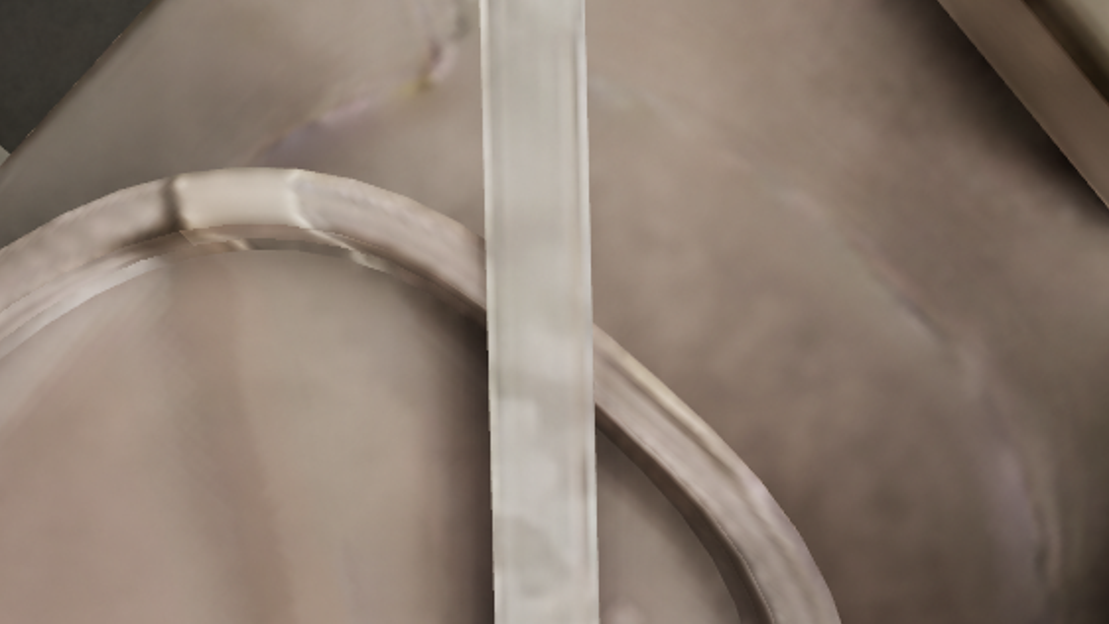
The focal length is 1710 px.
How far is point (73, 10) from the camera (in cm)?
73.1
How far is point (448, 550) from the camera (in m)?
0.222
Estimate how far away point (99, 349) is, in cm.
22.2
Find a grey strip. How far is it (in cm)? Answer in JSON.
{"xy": [546, 126], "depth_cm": 20.8}
